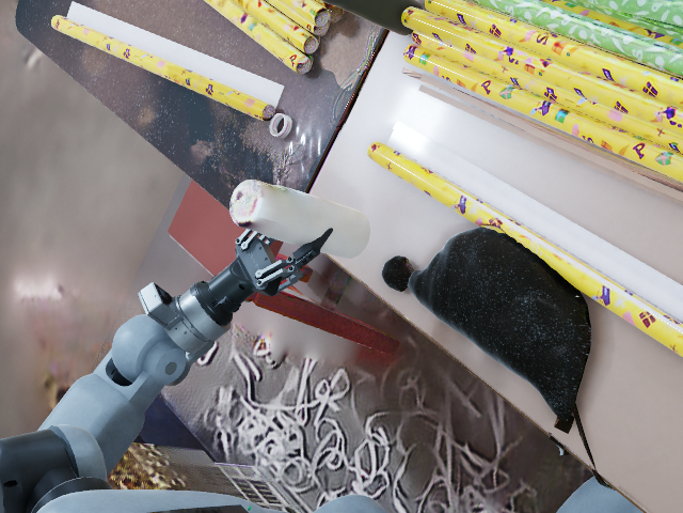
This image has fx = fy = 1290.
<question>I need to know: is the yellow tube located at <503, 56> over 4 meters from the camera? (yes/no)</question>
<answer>no</answer>
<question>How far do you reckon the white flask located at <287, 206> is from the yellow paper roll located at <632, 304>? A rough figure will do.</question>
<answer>Straight line: 0.4 meters.</answer>
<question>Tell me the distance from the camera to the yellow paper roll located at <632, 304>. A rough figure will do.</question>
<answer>About 1.5 meters.</answer>
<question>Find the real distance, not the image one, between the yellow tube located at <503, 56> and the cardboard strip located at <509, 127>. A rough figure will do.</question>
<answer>Around 0.1 meters.</answer>
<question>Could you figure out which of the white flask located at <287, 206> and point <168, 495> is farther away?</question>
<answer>The white flask located at <287, 206> is the more distant one.</answer>
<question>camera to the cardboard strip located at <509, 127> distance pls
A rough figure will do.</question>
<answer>I'd say 1.7 meters.</answer>
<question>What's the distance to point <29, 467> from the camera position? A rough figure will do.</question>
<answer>1.3 meters.</answer>
